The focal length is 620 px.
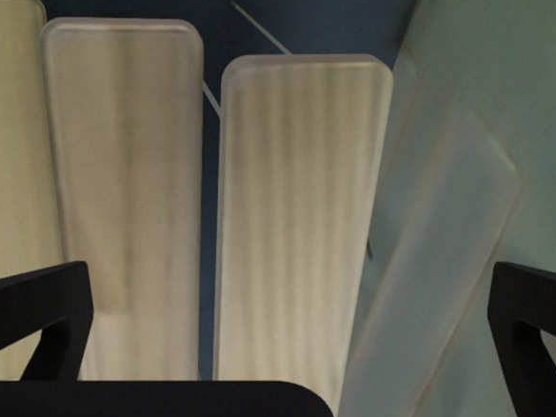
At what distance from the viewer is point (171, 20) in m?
0.225

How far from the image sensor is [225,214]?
209 millimetres

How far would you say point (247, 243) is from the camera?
0.217 metres

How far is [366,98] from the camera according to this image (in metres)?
0.203

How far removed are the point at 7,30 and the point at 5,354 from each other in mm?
168

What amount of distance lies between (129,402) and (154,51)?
0.184 m

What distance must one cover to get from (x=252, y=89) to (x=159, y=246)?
0.099 m

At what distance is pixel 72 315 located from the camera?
0.418 feet

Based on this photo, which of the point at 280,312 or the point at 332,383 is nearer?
the point at 280,312

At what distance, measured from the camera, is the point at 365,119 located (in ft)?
0.679

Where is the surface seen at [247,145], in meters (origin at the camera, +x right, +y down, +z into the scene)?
(-0.010, -0.020, 0.198)

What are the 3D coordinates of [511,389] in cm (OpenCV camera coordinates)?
(4.7, 3.7, 12.5)

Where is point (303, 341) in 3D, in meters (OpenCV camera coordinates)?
(0.010, 0.054, 0.249)

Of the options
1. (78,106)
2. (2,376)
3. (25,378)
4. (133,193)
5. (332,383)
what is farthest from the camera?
(2,376)

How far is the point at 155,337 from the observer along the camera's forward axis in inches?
11.28

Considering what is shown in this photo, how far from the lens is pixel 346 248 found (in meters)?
0.232

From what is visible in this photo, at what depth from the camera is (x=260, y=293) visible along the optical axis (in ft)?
0.756

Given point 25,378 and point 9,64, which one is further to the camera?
point 9,64

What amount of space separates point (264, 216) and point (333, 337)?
0.070 meters

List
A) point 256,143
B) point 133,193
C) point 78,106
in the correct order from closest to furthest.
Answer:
point 256,143 < point 78,106 < point 133,193

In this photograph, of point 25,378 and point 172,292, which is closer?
point 25,378

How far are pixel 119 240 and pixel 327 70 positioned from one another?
116mm

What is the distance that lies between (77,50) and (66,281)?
0.118 m
